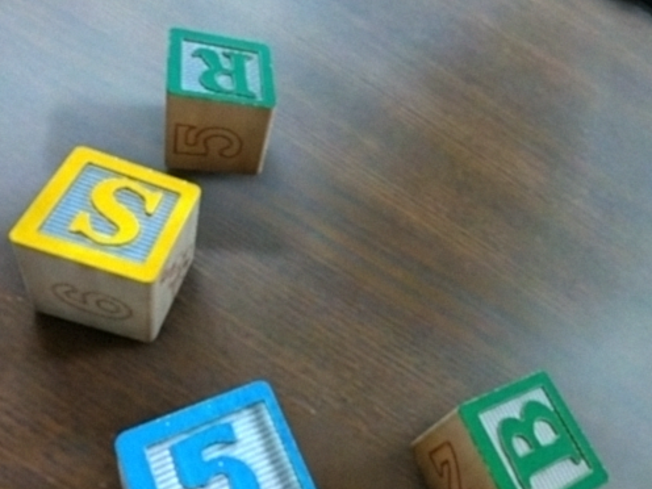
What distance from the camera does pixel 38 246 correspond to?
0.395 feet

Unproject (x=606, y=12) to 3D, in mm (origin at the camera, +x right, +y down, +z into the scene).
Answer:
(190, -155, 350)

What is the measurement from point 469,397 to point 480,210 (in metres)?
0.08

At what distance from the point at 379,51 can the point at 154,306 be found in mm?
168

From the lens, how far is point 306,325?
0.16 meters

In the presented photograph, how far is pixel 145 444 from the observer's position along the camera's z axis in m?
0.10

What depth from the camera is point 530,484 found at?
115mm

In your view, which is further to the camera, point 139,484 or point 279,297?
point 279,297

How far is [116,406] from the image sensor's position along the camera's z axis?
135mm

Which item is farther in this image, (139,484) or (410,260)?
(410,260)

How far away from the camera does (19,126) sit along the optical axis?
0.575 ft

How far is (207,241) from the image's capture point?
16.8cm

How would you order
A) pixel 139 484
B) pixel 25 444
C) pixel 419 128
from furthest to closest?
pixel 419 128, pixel 25 444, pixel 139 484

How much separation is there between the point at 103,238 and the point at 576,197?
0.618 ft

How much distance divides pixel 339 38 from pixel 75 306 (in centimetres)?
16.6

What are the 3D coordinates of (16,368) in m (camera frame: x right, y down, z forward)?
(-0.070, 0.029, 0.135)

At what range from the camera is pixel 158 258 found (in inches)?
4.94
